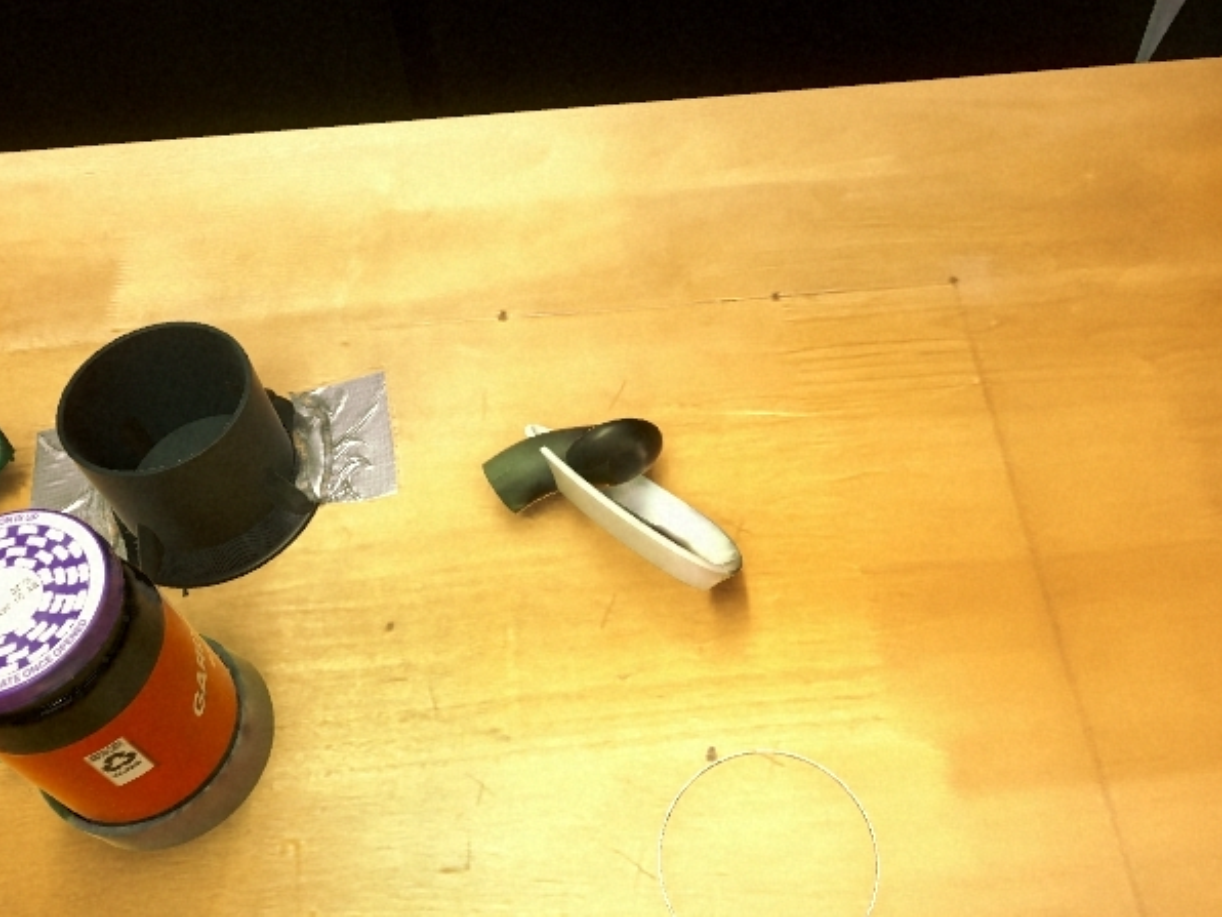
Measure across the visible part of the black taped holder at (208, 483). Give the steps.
Actual size ≈ 12.4 cm
Edges: (55, 423), (352, 502)
Apparent size = √((352 - 55)² + (502 - 423)²) = 307 px
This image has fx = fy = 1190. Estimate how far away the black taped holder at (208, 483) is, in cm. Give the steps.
Distance from the camera = focal length · actual size / apparent size = 1190 · 12.4 / 307 = 48.1 cm
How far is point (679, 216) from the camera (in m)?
0.62
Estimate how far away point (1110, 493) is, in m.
0.51
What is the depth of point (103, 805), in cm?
41.3
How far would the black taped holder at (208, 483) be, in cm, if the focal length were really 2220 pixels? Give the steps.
Distance from the camera = focal length · actual size / apparent size = 2220 · 12.4 / 307 = 89.7 cm
